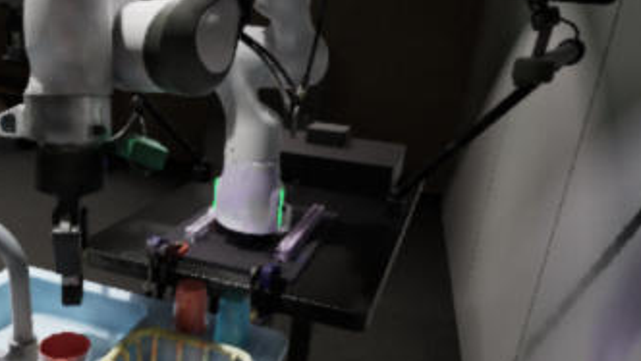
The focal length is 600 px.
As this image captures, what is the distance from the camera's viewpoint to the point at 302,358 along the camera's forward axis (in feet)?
7.192

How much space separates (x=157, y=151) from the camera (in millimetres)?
590

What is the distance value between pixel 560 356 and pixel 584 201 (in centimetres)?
38.8

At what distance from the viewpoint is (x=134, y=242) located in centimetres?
121.3

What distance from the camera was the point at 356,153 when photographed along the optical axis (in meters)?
1.865

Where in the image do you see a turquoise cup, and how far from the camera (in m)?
(232, 315), 0.618 m

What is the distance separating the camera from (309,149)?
1851mm

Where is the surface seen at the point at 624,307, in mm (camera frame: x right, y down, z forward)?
(565, 255, 1278)

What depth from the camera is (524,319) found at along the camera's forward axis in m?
1.981

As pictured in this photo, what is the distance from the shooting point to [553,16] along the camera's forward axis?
82.8 cm

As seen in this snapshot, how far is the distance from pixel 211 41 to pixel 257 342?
1.044 ft

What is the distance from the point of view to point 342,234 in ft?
4.701

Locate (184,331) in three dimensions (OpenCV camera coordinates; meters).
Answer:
(-0.153, 0.166, 0.635)

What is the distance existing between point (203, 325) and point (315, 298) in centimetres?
45.3
